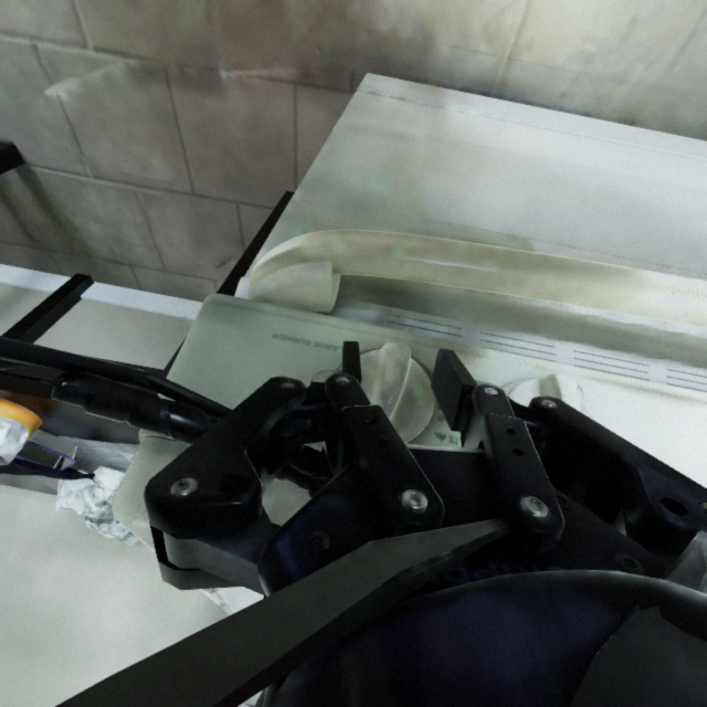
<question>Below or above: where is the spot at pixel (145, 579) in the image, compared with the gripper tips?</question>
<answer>In the image, the spot at pixel (145, 579) is below the gripper tips.</answer>
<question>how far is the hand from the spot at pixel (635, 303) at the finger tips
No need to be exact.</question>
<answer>My estimate: 6 inches.</answer>
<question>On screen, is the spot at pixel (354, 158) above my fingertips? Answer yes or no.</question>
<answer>Yes.</answer>
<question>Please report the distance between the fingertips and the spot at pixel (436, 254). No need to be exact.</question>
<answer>It's 3 inches.</answer>
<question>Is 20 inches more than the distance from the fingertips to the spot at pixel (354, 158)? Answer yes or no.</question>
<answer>yes</answer>
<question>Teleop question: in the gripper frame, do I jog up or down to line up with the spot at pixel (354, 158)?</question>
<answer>It's up.</answer>
